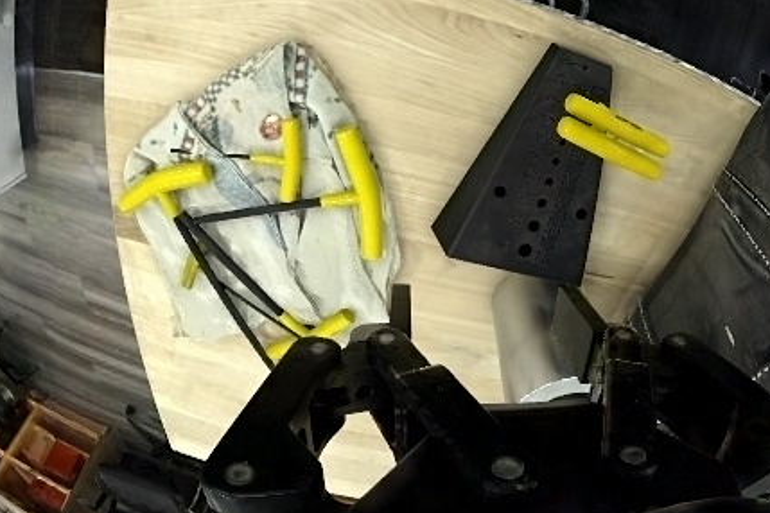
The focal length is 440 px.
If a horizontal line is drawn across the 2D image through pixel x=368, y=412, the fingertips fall above it.
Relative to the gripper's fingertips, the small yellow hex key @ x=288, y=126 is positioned 0.128m left, 0.058m up and 0.202m forward.
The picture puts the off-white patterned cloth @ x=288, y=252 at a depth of 0.404m.
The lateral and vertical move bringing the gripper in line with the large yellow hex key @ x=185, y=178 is 0.233m left and 0.017m up.
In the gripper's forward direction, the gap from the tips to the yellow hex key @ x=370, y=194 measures 0.211m.
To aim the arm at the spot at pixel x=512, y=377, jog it 0.054m right and 0.135m down.
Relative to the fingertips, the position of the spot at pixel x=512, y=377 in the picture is lower.
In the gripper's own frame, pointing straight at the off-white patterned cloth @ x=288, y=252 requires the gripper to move down.
